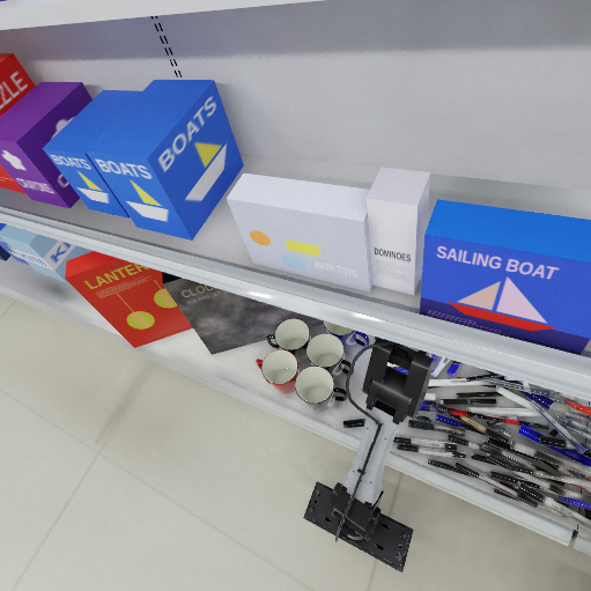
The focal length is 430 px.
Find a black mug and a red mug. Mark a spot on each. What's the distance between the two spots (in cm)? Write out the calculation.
Black mug: pixel (317, 386), depth ≈ 109.9 cm
Red mug: pixel (283, 381), depth ≈ 113.5 cm
Offset in the image plane ≈ 8.2 cm
Depth offset = 113.5 - 109.9 = 3.6 cm
Distance = √(offset in the image plane² + depth offset²) = √(8.2² + 3.6²) = 9.0 cm
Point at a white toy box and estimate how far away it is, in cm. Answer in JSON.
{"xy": [332, 252], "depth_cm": 66.1}
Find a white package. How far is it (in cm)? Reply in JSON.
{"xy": [391, 218], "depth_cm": 56.3}
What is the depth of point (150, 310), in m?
1.225
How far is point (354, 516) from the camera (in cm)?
79.6
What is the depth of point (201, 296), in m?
1.040
